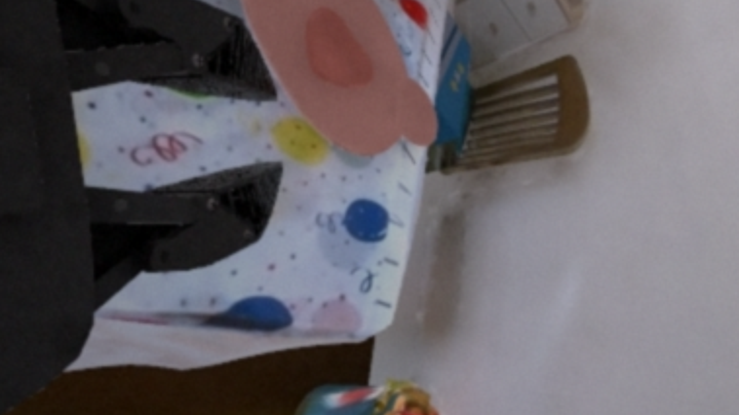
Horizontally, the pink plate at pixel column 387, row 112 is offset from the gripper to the right.
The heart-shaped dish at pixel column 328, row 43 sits 7 inches from the gripper's fingertips.
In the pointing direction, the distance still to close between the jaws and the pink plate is 7 inches.
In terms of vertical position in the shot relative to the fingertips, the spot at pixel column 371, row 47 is further up.
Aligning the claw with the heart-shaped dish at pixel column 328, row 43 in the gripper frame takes 1 inch to the left and 3 inches up.
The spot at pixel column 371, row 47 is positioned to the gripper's right.
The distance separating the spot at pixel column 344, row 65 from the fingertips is 7 inches.
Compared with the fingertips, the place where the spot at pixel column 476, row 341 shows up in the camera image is lower.
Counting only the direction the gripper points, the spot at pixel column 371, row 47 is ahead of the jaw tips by 8 inches.
